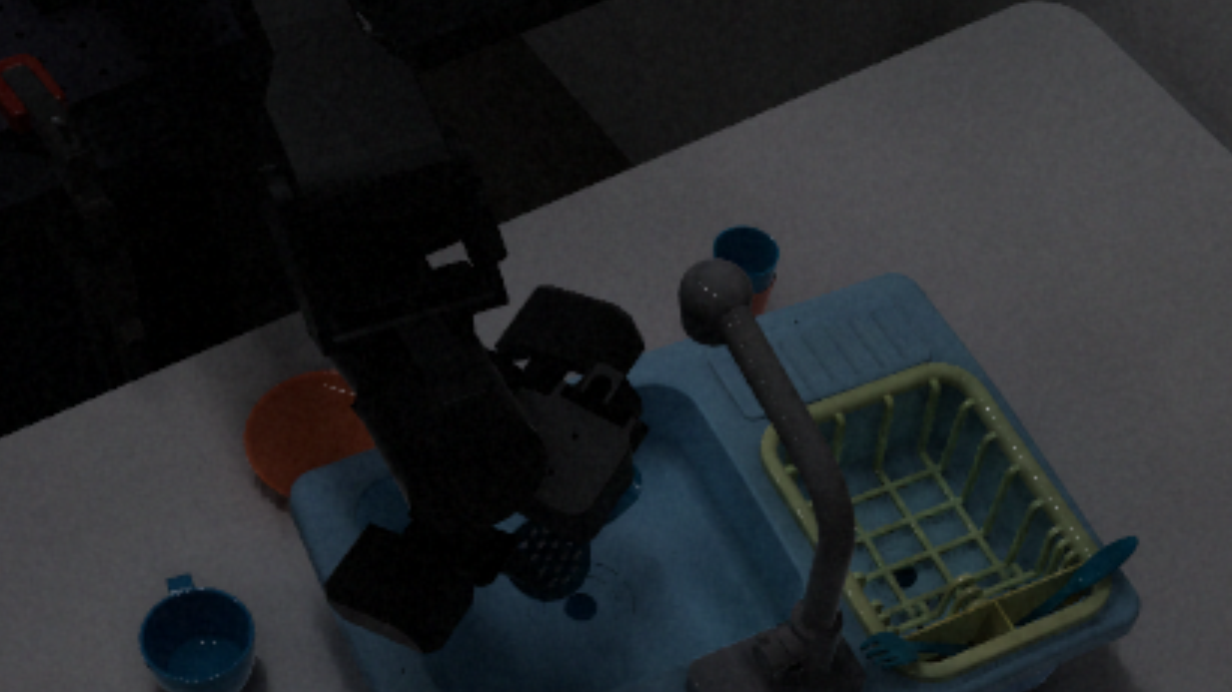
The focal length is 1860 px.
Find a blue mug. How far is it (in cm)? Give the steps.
Location: (217, 642)
Endpoints: (145, 617), (251, 669)
Size in the image = sqrt((251 - 145)^2 + (669 - 617)^2) = 118 px
Real size ≈ 6.1 cm
Depth = focal length * real size / size in the image = 1860 * 6.1 / 118 = 96.2 cm
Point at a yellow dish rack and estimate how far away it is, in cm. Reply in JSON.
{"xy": [996, 621], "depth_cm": 98.9}
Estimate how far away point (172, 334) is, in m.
1.379
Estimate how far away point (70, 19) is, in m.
1.084
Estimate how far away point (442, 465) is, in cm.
70.9
